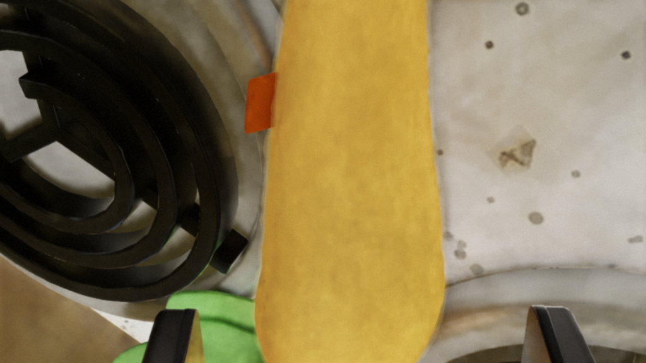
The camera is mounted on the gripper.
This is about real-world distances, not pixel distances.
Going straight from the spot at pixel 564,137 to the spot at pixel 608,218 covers 0.02 metres.
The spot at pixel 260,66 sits 0.15 metres from the camera.
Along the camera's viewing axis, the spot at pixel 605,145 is 0.14 metres out.
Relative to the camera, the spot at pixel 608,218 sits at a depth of 0.15 metres.
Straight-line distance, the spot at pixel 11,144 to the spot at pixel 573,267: 0.14 metres.
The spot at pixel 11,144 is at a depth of 0.19 metres.
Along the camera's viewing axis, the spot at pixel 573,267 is 0.16 metres out.
